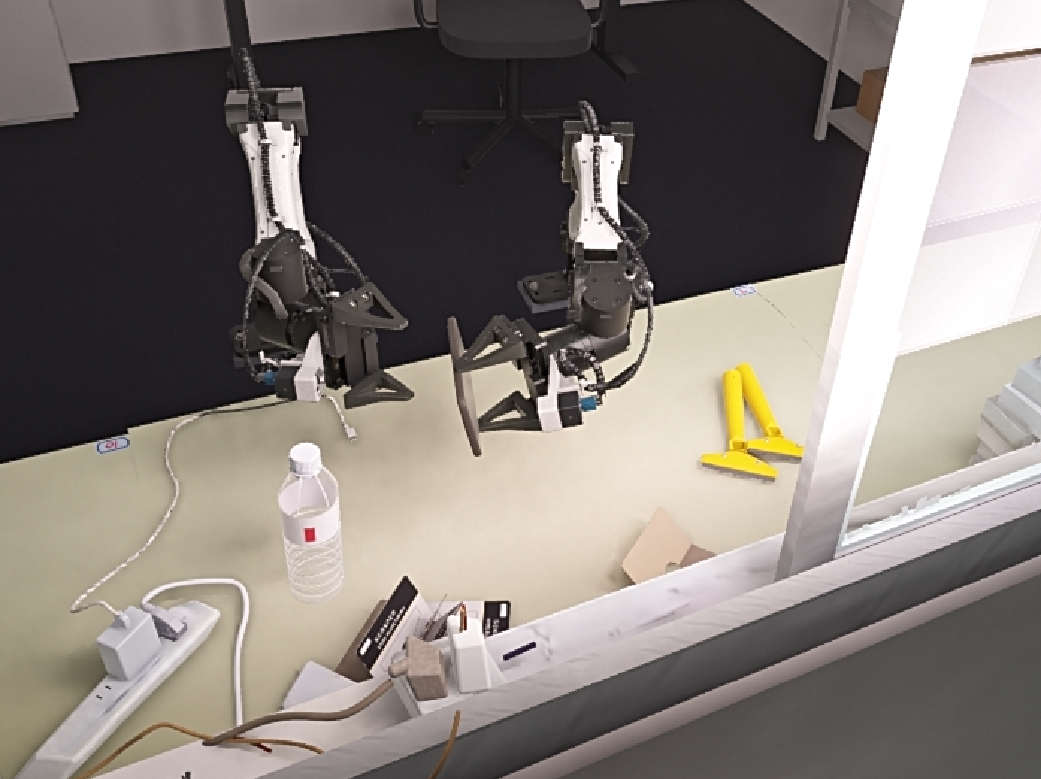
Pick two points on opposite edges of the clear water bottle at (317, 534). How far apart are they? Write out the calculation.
Real span ~ 6.3 cm
Endpoints: (284, 538), (341, 532)
Span in the image = sqrt((341 - 284)**2 + (538 - 532)**2) = 57 px
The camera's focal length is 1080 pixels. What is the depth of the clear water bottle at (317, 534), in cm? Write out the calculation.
Distance = focal length * real span / span in the image = 1080 * 6.3 / 57 = 119.4 cm
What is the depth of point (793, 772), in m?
1.27
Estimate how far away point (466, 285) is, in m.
3.07
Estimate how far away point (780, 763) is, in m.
1.24
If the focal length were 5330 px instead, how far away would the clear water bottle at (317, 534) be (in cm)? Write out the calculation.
Distance = focal length * real span / span in the image = 5330 * 6.3 / 57 = 589.1 cm
